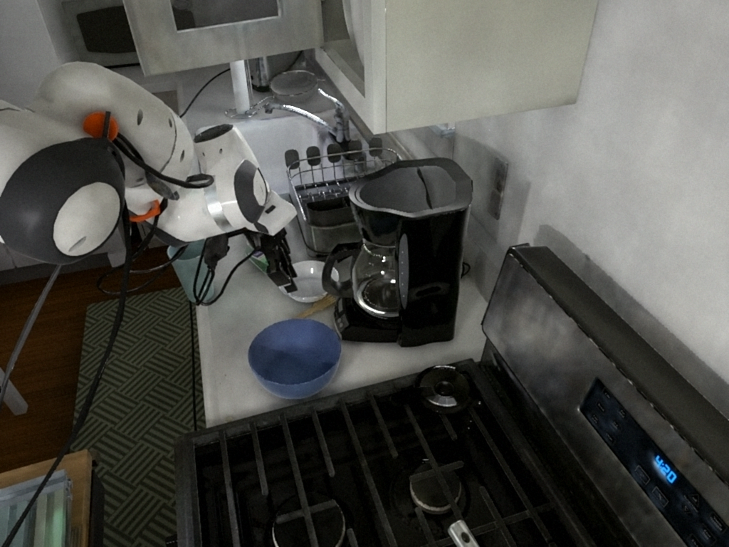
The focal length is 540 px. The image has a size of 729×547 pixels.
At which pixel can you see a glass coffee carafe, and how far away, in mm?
(378,274), 1015 mm

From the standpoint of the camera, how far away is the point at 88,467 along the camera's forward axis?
3.061ft

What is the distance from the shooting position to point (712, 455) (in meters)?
0.559

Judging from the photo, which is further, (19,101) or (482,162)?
(19,101)

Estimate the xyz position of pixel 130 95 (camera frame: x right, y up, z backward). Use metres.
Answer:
(-0.227, 0.173, -0.528)

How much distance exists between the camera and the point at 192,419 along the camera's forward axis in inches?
81.36

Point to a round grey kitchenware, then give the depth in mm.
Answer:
(305,89), 2235 mm

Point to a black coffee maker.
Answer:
[428, 196]

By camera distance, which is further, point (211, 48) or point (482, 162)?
point (482, 162)

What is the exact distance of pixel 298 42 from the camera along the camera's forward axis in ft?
3.130

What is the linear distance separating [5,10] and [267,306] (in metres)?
1.823

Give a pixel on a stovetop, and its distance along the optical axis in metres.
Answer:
(183, 486), 0.825 metres

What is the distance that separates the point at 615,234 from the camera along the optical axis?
31.94 inches

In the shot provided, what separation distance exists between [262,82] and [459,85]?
1.684 m

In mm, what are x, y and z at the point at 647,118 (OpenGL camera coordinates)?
(368, 201, -708)

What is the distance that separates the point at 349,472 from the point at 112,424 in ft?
4.911

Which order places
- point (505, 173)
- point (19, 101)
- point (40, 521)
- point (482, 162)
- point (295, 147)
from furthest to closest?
point (19, 101) → point (295, 147) → point (482, 162) → point (505, 173) → point (40, 521)

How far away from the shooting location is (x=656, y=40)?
67.0 centimetres

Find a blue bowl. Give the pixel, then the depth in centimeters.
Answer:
(312, 353), 107.3 centimeters

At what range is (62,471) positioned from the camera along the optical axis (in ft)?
2.864

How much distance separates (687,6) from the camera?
0.619 meters

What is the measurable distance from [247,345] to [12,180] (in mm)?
722

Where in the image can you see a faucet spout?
[332,129]
